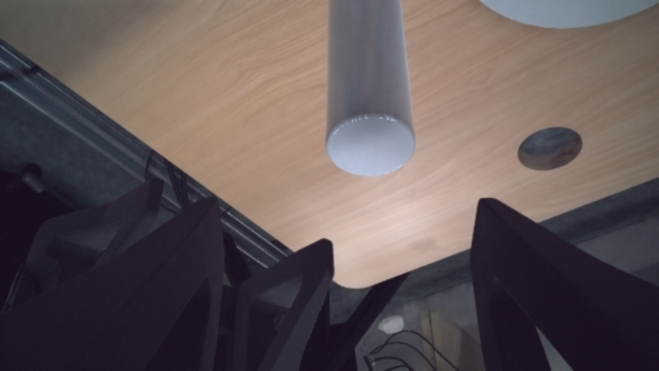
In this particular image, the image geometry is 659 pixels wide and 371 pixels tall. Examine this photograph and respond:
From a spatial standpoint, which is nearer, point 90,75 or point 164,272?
point 164,272

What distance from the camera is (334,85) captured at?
15.3cm

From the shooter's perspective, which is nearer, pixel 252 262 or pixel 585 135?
pixel 585 135

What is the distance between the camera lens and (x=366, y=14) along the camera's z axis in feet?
0.54

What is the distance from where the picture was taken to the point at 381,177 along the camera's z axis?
55.0cm

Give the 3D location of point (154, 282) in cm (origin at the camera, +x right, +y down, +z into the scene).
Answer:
(-2.0, 1.1, 7.7)

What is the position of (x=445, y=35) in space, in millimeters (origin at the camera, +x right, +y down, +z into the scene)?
(77, -99, 439)

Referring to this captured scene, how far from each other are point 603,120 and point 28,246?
46.28 inches

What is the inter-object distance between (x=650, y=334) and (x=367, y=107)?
89 millimetres

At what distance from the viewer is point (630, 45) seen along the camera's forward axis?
44.6 cm

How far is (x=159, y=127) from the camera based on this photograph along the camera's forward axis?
50.5cm

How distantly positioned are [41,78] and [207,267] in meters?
1.25

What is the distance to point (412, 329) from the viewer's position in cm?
195.6

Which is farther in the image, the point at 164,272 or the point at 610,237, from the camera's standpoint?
the point at 610,237

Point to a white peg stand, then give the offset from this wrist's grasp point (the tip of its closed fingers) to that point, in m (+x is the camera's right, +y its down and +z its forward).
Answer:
[361, 32], offset (0.005, -0.044, 0.041)

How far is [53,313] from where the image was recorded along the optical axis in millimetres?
66

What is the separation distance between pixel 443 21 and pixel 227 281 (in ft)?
4.65

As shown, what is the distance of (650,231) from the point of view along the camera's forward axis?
1591mm
